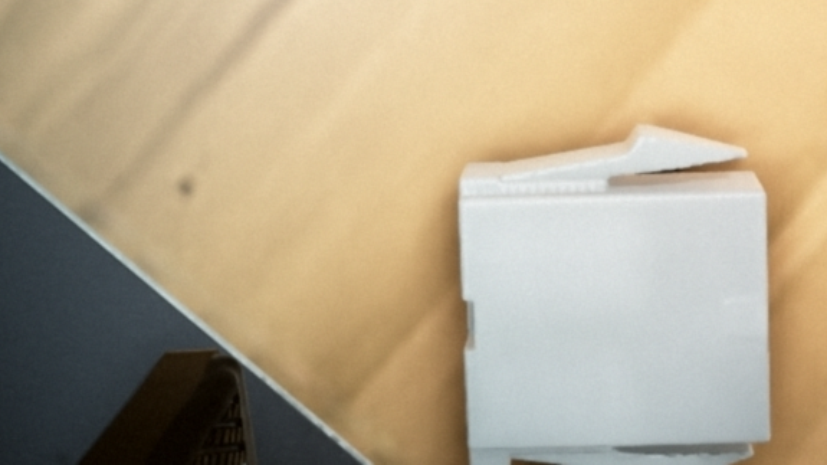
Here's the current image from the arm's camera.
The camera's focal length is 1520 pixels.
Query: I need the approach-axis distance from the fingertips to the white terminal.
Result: Only counting the approach direction, the white terminal is forward of the fingertip plane by 1.1 centimeters.
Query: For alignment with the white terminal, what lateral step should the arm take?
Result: Centering the tool tip on the white terminal calls for a sideways translation of 0.1 centimeters left.
